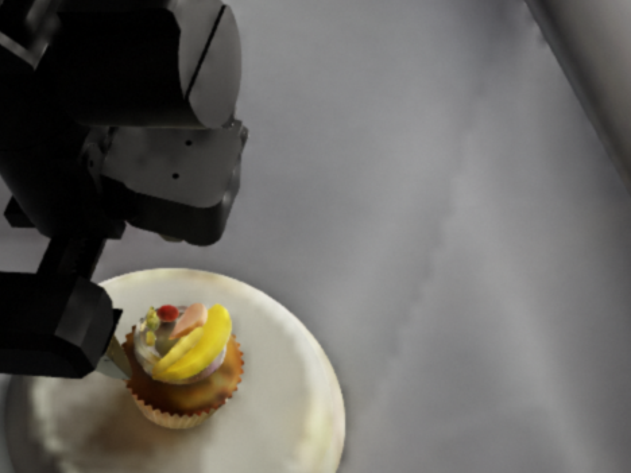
depth check: the spot at [628, 285] vs the cupcake at [163, 379], which is farther
the spot at [628, 285]
Using depth, how far is the spot at [562, 321] from the spot at [628, 285]? Round it. Don't use digits.
two inches
farther from camera: the spot at [116, 345] than the spot at [378, 128]? Return a boolean.
false
How far off is the spot at [12, 140] from whoever took this picture? Round it. Don't use digits.
twenty-eight inches
Guess how far the spot at [345, 239] is from the lens. Round it. Don't use digits.
forty inches
depth of the spot at [492, 403]
Round it. Don't use digits.
thirty-eight inches
Give me the depth of the spot at [562, 321]. Round it. Don't use digits.
thirty-nine inches
